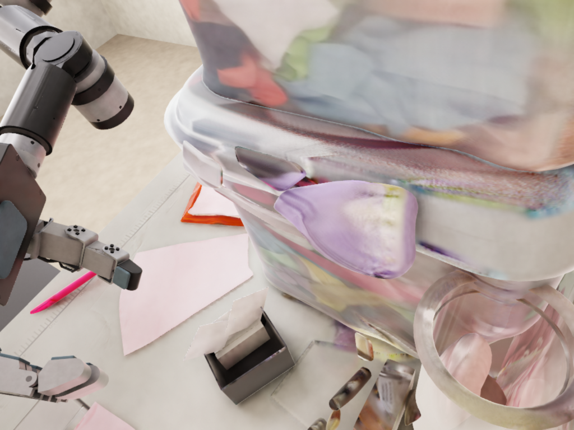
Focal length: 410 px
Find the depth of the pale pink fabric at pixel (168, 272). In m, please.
0.554 m
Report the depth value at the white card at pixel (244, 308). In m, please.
0.418 m
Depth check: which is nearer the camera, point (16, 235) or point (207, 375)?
Point (16, 235)
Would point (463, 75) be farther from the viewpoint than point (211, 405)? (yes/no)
No
